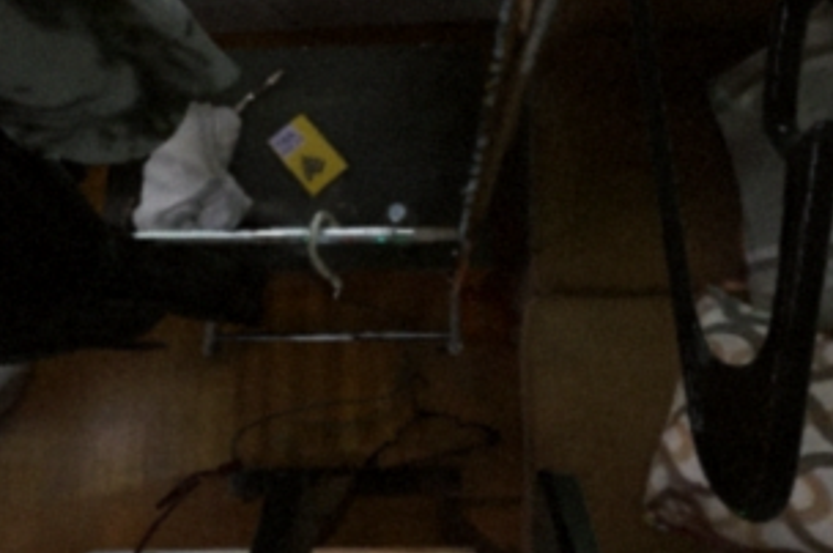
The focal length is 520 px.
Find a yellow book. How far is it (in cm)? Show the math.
Location: (300, 138)
Edge pixels: (285, 128), (332, 183)
Size in the image = √((332 - 285)² + (183 - 128)²) = 72 px
True size ≈ 17.7 cm
Depth = focal length · true size / size in the image = 520 · 17.7 / 72 = 127.8 cm
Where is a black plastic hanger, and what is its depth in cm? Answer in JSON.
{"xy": [760, 392], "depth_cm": 12.9}
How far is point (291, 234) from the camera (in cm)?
74.6
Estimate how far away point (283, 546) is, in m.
0.09
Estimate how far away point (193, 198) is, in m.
1.16
